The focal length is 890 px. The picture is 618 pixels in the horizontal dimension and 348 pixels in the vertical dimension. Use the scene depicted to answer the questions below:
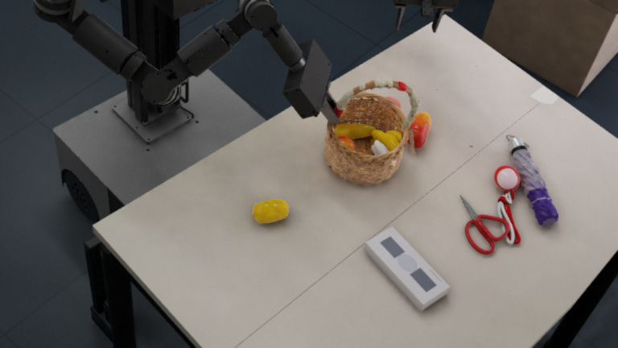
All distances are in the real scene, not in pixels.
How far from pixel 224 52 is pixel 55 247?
1.235m

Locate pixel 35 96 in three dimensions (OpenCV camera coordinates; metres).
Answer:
(-0.979, -0.278, 3.173)

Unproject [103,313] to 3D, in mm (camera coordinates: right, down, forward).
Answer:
(-597, 405, 2570)

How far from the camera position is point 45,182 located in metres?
2.935

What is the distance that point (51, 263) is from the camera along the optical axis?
274.1 cm

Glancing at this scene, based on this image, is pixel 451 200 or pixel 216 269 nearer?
pixel 216 269

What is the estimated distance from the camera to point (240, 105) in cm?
281.7

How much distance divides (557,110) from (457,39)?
1.106 ft

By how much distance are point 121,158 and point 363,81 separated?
2.648 ft

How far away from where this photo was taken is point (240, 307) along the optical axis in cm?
180.7

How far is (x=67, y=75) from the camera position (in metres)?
3.256

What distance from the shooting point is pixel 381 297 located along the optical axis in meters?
1.857

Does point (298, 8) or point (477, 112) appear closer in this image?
point (477, 112)

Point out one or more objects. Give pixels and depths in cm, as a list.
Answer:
- wicker basket (351,168): 199.5 cm
- white box (421,283): 185.5 cm
- red scissors (475,221): 200.2 cm
- yellow fruit (275,205): 192.2 cm

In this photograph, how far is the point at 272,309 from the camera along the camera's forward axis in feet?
5.942

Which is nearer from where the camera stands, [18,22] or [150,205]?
[150,205]

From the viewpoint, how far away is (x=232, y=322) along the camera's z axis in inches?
70.17

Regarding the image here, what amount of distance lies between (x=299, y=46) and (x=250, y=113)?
0.890 m
